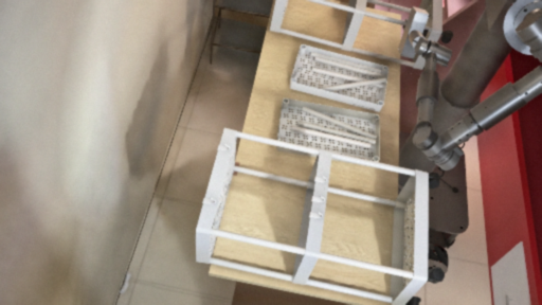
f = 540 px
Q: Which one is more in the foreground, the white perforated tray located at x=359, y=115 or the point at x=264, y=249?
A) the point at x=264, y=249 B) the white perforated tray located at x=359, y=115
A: A
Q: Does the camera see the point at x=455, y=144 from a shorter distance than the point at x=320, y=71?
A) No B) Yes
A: B
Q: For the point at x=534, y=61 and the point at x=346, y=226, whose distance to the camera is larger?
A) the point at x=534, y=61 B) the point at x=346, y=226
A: A
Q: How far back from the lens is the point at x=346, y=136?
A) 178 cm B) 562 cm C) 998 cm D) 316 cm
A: A
